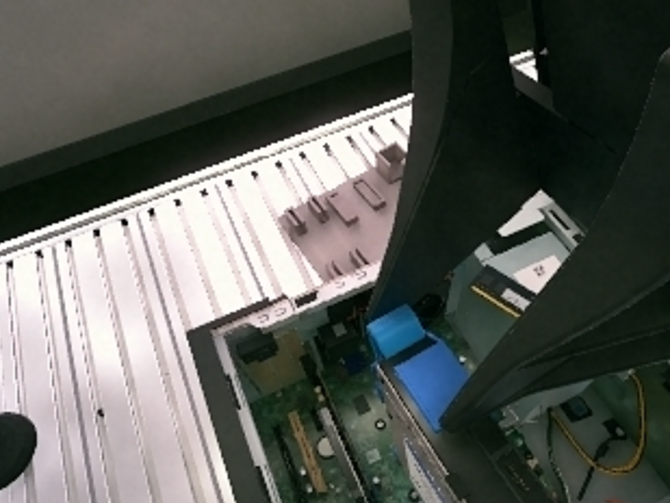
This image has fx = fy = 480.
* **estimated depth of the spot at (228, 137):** 200 cm
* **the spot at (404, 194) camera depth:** 15 cm
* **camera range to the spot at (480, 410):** 14 cm
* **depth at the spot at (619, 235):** 9 cm
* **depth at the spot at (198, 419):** 53 cm
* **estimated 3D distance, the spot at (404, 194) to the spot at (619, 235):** 7 cm
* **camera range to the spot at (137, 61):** 180 cm
